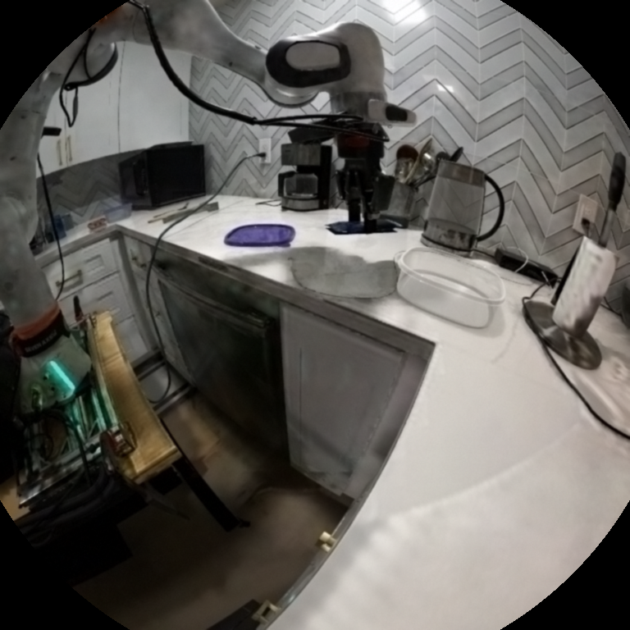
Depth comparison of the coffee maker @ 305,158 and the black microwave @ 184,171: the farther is the black microwave.
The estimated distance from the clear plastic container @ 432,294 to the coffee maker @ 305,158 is 67.2 centimetres.
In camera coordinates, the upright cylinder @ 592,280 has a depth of 21.7 centimetres.
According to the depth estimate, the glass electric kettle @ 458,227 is 52.3 centimetres from the camera.
